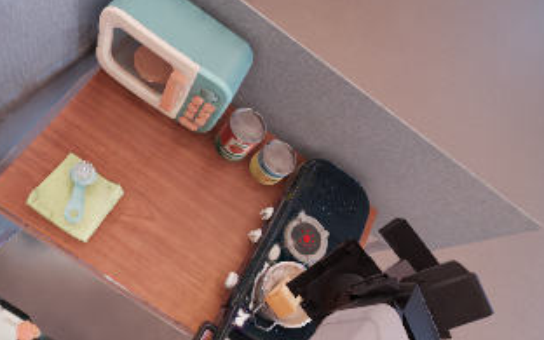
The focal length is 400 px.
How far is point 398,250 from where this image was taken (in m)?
0.454

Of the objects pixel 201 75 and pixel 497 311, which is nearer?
pixel 201 75

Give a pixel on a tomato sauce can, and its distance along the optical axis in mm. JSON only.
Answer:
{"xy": [234, 149], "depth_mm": 685}

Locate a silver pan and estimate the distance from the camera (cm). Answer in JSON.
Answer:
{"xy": [290, 267], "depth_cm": 63.3}

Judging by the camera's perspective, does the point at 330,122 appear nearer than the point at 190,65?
No

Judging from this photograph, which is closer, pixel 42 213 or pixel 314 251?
pixel 42 213

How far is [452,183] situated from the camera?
0.718 metres

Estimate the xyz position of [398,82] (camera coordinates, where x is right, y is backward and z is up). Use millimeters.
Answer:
(600, -2163, 424)

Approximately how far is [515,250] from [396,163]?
5.584 feet

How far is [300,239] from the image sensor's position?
0.682m

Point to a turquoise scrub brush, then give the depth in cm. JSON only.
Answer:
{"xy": [77, 171], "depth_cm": 57.1}

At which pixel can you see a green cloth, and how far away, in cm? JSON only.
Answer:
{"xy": [96, 201], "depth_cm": 58.2}

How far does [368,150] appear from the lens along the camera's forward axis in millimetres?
735

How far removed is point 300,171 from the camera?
73.8 centimetres

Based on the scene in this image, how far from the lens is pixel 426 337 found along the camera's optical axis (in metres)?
0.304

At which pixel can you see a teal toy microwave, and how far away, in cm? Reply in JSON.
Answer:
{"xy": [182, 40], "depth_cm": 58.6}

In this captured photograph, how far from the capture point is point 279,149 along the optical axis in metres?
0.727

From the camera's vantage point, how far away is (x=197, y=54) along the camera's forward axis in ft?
1.937

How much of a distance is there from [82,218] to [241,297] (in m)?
0.273

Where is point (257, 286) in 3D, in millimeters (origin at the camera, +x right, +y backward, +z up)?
(-28, -615, -185)

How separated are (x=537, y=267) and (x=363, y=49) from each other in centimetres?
134.8

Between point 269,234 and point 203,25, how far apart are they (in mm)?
347
